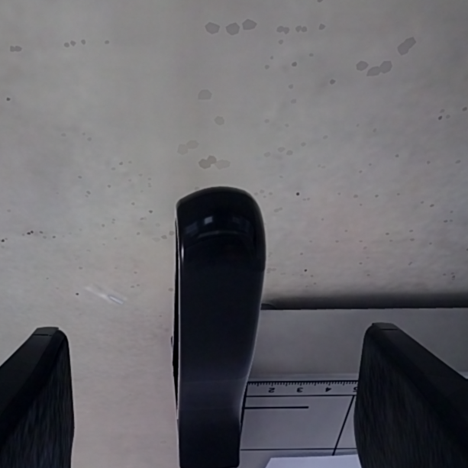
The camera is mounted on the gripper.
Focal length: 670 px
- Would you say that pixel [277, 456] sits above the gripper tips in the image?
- No.
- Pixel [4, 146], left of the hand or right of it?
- Left.
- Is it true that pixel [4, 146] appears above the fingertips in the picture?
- Yes.
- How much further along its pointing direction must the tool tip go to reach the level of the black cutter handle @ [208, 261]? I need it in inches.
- 1.0 inches.
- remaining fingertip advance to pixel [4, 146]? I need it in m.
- 0.097 meters.
